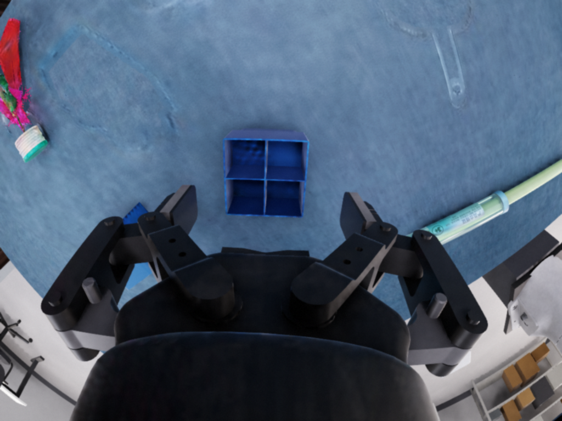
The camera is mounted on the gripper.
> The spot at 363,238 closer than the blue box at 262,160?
Yes.
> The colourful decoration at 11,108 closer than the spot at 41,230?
Yes.
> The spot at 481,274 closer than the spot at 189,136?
No.
